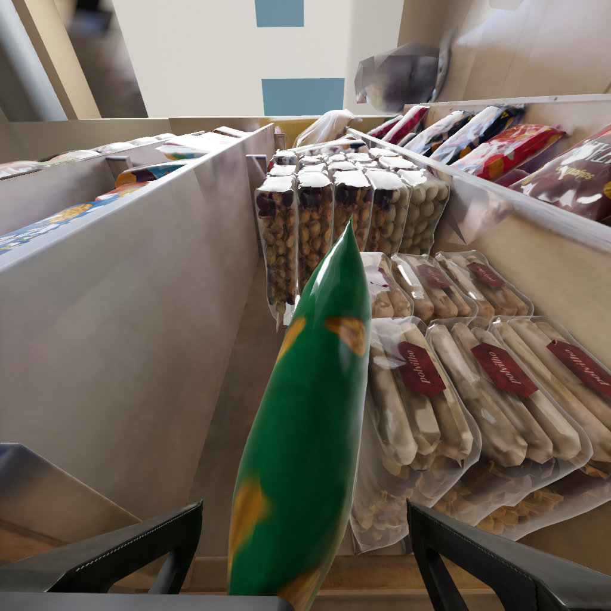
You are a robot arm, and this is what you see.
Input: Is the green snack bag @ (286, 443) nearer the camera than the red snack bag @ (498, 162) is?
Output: yes
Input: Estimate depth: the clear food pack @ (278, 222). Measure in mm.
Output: 349 millimeters
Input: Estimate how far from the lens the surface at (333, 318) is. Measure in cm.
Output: 13.9 centimeters
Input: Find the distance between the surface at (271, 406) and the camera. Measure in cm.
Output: 11.3 centimeters
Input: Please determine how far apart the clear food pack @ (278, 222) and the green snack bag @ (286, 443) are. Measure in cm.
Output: 30.4 centimeters
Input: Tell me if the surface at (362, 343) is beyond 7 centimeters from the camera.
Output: yes
